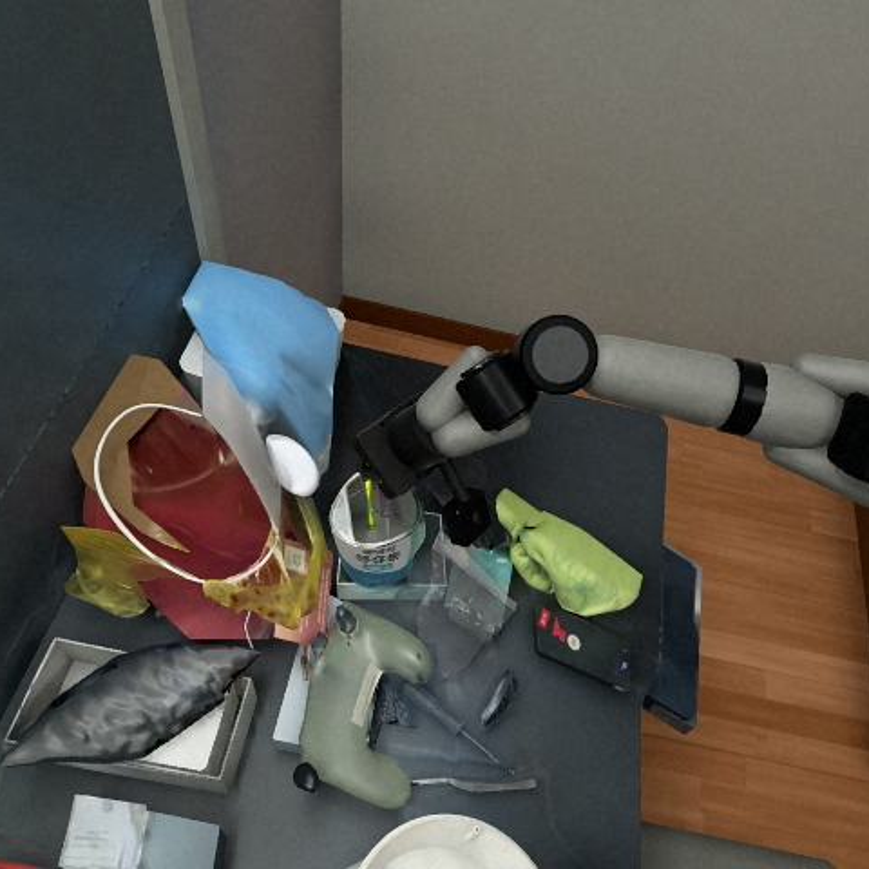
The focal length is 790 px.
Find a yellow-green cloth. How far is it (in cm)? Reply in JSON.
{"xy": [578, 591], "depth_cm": 92.4}
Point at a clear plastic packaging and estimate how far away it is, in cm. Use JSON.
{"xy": [453, 614], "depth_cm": 85.3}
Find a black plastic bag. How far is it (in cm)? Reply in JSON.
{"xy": [147, 683], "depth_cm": 74.2}
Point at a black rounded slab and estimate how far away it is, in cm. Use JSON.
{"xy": [609, 658], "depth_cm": 90.0}
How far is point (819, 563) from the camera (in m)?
1.918
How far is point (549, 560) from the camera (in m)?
0.936
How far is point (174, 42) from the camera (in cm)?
80.9
